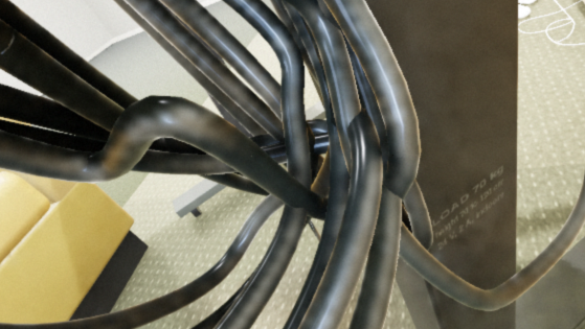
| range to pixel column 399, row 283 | 28 cm |
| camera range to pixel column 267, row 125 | 12 cm |
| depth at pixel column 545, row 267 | 15 cm |
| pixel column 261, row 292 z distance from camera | 8 cm |
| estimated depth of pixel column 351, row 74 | 8 cm |
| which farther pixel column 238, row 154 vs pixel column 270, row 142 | pixel column 270, row 142 |
